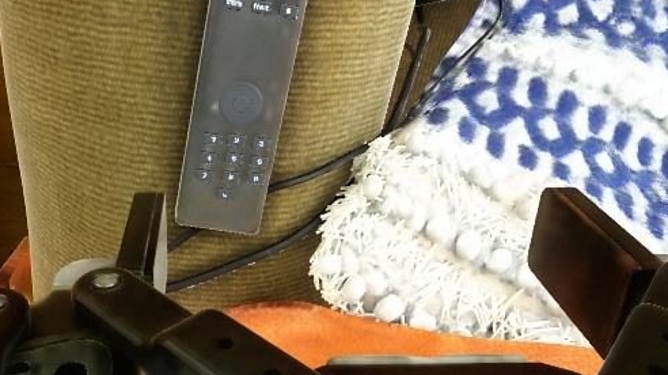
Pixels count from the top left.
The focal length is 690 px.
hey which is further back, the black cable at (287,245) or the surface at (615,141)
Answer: surface at (615,141)
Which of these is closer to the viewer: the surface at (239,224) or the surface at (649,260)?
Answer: surface at (649,260)
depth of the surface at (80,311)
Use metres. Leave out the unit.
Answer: 0.108
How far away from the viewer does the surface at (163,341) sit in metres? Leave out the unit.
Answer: 0.094
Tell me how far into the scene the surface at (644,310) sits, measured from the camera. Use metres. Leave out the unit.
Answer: 0.110
